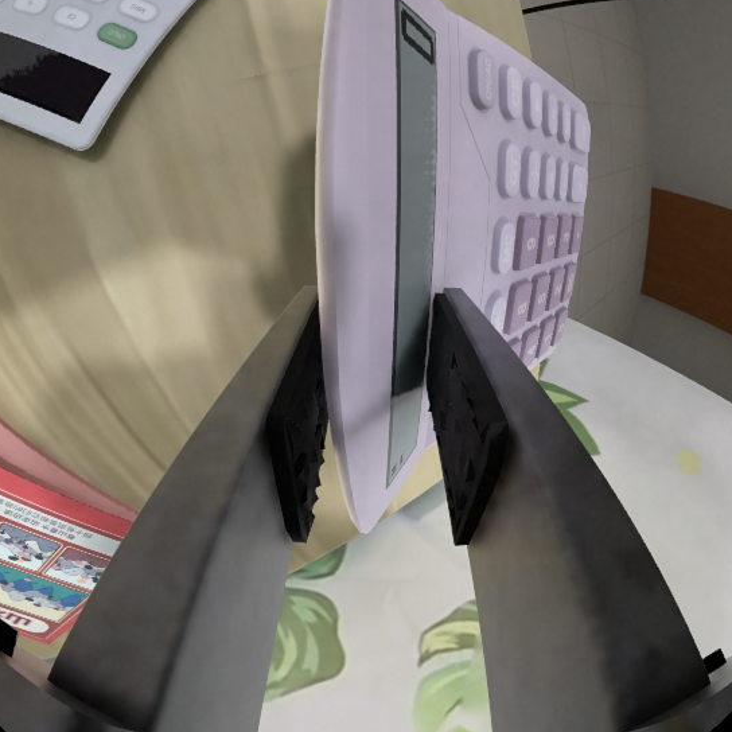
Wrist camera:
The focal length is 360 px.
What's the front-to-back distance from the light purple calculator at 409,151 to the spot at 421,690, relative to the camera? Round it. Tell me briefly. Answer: Looks like 13cm.
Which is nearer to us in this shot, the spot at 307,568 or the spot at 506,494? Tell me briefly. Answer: It looks like the spot at 506,494 is nearer.
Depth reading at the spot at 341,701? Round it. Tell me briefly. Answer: Roughly 18cm from the viewpoint.
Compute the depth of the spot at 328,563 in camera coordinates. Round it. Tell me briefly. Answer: Around 28cm.
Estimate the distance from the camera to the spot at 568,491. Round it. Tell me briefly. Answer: I'd estimate 3cm.
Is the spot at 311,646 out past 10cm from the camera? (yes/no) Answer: Yes.
